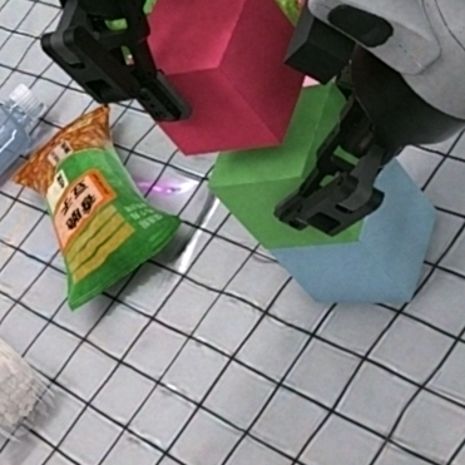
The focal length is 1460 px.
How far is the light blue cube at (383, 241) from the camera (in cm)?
94.1
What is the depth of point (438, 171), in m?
0.973
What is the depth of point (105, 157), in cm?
114.6
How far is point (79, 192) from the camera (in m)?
1.110
